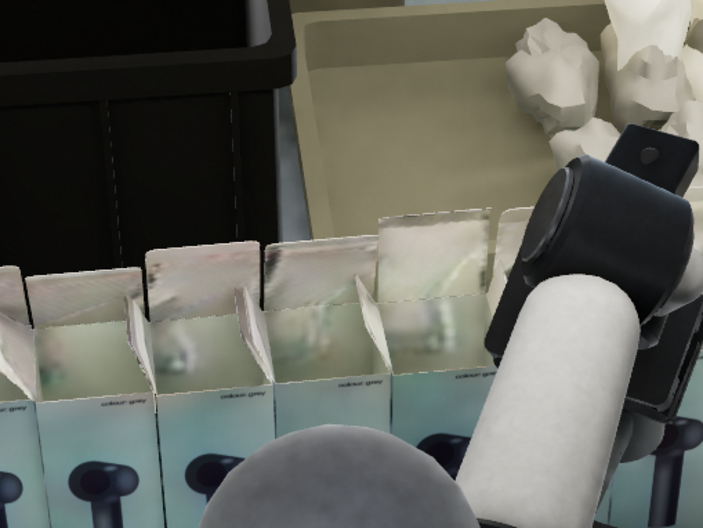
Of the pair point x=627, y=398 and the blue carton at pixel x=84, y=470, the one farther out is the blue carton at pixel x=84, y=470.
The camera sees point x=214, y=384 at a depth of 1.36 metres.
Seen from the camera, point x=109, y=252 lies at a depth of 1.52 metres.
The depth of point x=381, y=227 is 1.30 metres.
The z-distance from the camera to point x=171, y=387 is 1.36 metres.
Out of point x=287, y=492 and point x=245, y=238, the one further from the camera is point x=245, y=238.
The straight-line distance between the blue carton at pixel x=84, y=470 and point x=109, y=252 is 0.25 metres.
